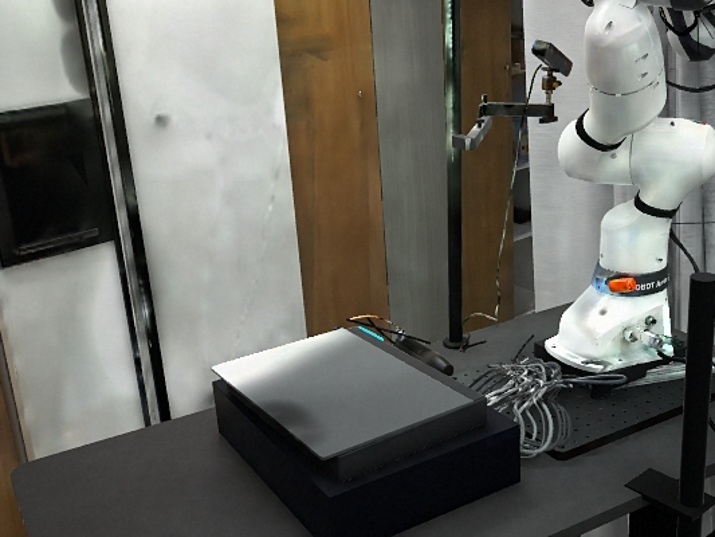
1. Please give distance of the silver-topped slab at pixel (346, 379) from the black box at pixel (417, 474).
0.20 m
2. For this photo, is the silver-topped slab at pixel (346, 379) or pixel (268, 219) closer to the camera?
the silver-topped slab at pixel (346, 379)
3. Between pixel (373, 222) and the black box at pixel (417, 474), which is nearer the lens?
the black box at pixel (417, 474)
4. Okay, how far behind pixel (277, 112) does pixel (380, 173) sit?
0.47 m
